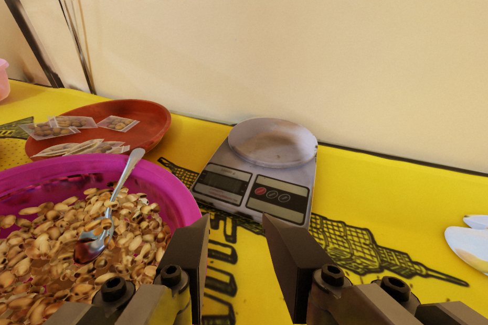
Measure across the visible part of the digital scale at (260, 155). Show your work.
Real span ≈ 15.6 cm
Edges: (208, 161), (315, 178)
Span in the image = sqrt((315 - 208)^2 + (178 - 161)^2) = 108 px
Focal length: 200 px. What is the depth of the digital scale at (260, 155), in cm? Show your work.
Distance = focal length * real span / span in the image = 200 * 15.6 / 108 = 28.9 cm
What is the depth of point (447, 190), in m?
0.28
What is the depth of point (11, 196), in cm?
20.4
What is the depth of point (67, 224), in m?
0.20
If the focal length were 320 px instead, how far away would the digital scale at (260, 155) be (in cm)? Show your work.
Distance = focal length * real span / span in the image = 320 * 15.6 / 108 = 46.2 cm
